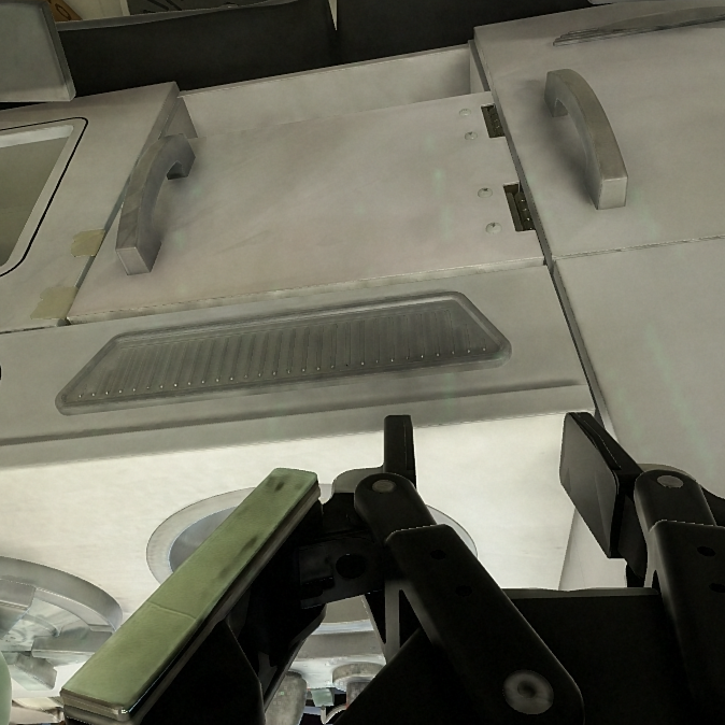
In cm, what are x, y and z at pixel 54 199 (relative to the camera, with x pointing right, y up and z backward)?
(-20.1, 10.6, -39.6)

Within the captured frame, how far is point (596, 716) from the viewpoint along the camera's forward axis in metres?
0.07

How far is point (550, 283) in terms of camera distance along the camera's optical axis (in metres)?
0.27

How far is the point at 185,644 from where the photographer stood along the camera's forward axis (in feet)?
0.26

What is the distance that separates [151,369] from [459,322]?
0.447 feet

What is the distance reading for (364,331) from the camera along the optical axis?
261mm

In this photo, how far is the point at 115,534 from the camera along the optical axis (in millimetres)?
278

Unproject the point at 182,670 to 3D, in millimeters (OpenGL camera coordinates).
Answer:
(-23, -40, -78)

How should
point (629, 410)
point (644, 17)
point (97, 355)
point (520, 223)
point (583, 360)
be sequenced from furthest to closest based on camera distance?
point (644, 17) > point (520, 223) > point (97, 355) > point (583, 360) > point (629, 410)

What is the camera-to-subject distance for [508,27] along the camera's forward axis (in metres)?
0.46

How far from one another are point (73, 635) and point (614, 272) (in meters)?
0.34

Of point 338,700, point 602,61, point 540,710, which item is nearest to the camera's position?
point 540,710

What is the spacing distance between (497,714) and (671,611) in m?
0.03

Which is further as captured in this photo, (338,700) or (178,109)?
(338,700)

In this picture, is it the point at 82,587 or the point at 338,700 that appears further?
the point at 338,700

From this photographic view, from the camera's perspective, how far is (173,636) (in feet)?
0.26

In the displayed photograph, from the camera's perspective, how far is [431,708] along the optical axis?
7.5 centimetres

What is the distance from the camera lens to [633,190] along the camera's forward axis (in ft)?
0.99

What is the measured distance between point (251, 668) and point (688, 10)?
20.25 inches

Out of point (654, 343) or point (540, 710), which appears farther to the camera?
point (654, 343)

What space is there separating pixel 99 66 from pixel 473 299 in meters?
0.46

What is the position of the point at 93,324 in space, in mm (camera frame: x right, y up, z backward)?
(-133, 19, -300)

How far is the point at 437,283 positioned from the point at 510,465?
0.298 ft
